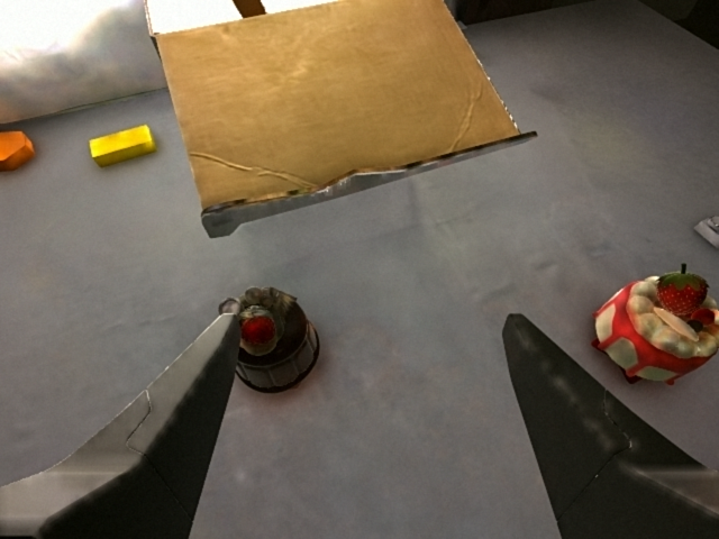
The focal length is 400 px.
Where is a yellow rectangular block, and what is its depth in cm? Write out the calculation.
Location: (135, 148)
Opposite edges: (118, 132), (126, 160)
Apparent size = sqrt((126 - 118)**2 + (160 - 132)**2) = 29 px
True size ~ 3.2 cm
Depth = focal length * true size / apparent size = 400 * 3.2 / 29 = 44.1 cm
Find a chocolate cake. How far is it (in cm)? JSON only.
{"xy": [281, 332], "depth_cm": 23.6}
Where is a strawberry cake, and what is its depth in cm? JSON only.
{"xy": [655, 323], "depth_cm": 24.4}
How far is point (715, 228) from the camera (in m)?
0.346
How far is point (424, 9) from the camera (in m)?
0.252
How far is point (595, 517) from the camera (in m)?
0.088
